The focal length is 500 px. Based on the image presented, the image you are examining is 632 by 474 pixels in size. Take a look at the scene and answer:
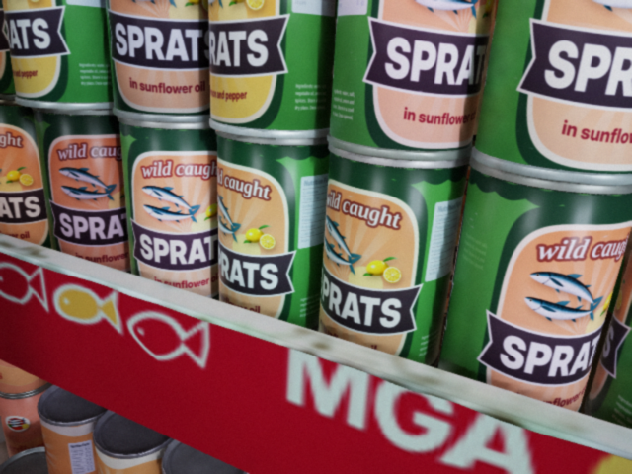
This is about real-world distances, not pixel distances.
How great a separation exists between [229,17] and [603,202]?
0.135 metres

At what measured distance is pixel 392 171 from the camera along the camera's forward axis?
6.61 inches

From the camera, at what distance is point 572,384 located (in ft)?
0.552

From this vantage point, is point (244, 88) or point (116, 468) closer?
point (244, 88)

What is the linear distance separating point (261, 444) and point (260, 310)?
54 millimetres

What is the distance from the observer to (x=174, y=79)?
0.204 m

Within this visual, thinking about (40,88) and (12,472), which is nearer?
(40,88)

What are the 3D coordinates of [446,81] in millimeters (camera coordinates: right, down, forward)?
(41, -48, 157)

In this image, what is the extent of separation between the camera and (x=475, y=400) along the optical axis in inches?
5.67

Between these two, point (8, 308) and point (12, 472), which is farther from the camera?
point (12, 472)

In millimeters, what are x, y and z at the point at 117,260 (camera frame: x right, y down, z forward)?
(-104, 12, 263)

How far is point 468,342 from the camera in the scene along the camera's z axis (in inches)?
6.89

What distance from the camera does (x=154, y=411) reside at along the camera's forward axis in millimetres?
209

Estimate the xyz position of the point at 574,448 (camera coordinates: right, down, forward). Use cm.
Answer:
(6.7, 5.5, 13.2)

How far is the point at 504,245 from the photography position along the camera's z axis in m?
0.157

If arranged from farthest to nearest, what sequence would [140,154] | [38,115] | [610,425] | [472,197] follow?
[38,115] → [140,154] → [472,197] → [610,425]

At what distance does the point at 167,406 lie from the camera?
0.204 metres

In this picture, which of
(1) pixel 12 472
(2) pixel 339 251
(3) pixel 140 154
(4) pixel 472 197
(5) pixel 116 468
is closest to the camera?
(4) pixel 472 197

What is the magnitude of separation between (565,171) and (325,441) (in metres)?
0.114

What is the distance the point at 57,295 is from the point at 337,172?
0.132 m

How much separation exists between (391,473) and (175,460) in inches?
7.28

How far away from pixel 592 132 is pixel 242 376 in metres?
0.134

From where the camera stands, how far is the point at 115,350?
0.209 metres
